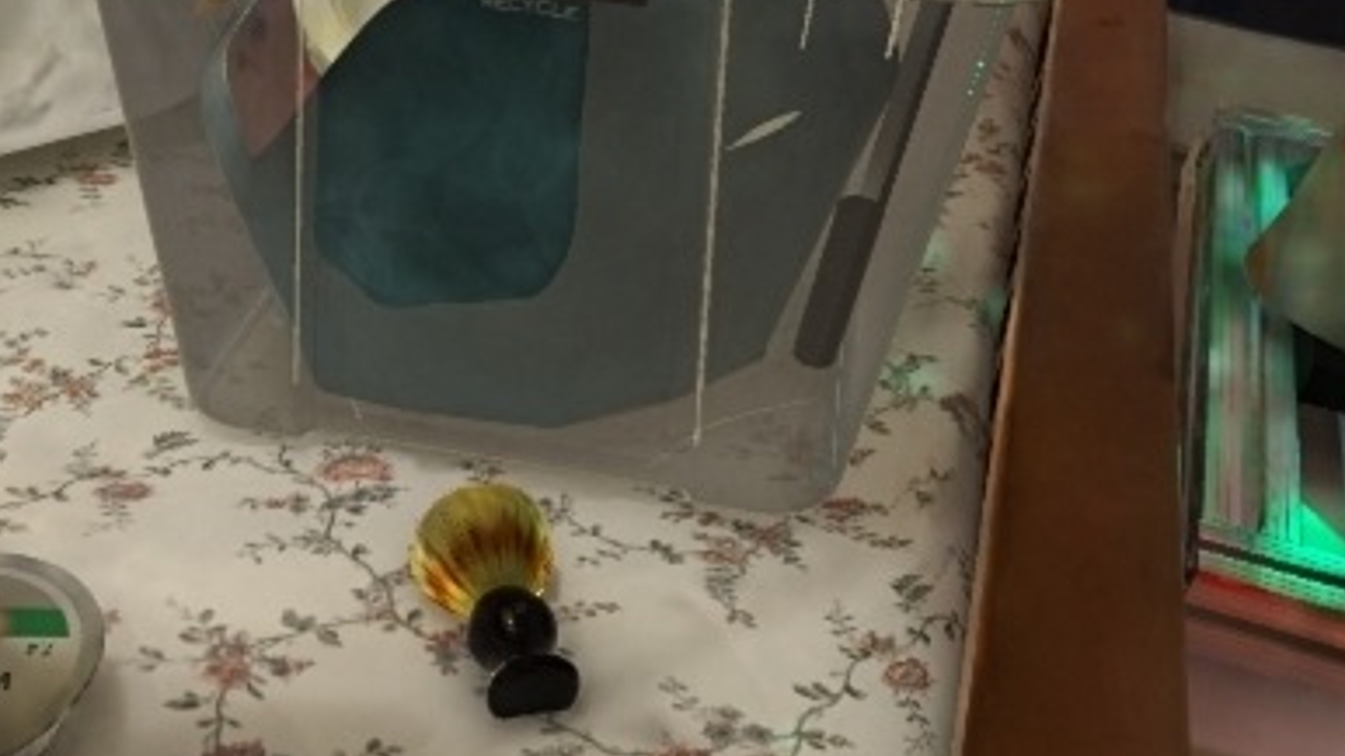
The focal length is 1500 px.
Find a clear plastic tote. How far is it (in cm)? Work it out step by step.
Location: (747, 186)
Edge pixels: (108, 50), (971, 128)
Size in the image = √((971 − 108)² + (128 − 50)²) = 867 px
True size ≈ 34.1 cm
Distance from the camera = focal length × true size ÷ size in the image = 1500 × 34.1 ÷ 867 = 59.0 cm
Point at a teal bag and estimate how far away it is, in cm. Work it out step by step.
Location: (500, 78)
Edge pixels: (317, 139), (578, 157)
Size in the image = √((578 − 317)² + (157 − 139)²) = 262 px
True size ≈ 11.1 cm
Distance from the camera = focal length × true size ÷ size in the image = 1500 × 11.1 ÷ 262 = 63.5 cm
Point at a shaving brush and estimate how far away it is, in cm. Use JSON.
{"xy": [458, 566], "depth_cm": 61.5}
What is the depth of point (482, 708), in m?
0.586
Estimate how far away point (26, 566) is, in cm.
58.1
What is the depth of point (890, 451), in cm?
76.0
